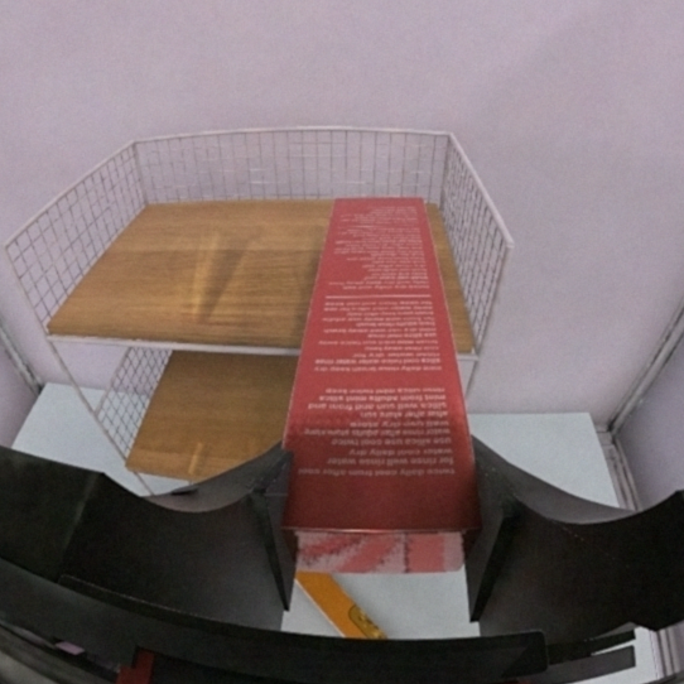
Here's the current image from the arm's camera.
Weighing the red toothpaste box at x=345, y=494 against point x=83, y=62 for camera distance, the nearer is the red toothpaste box at x=345, y=494.
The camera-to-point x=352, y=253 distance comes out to 191 mm.
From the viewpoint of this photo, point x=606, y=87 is 322 mm away.
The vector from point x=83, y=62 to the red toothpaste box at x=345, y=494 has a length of 519 mm.
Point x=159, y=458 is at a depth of 366 mm.
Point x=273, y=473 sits 95 mm from the camera.
